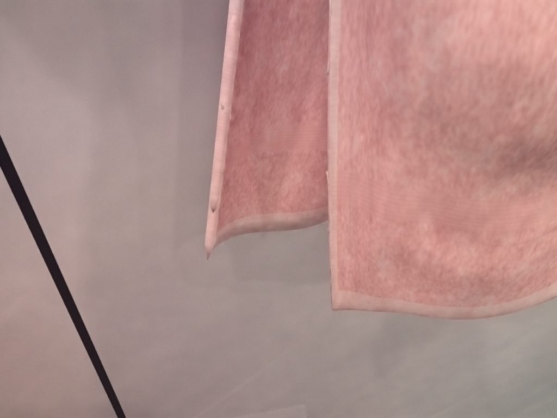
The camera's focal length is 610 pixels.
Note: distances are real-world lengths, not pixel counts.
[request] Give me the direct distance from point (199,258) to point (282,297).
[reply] 5.7 cm
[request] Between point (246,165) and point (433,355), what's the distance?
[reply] 26.2 cm
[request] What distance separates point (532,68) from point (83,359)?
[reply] 28.7 cm
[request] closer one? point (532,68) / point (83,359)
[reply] point (532,68)
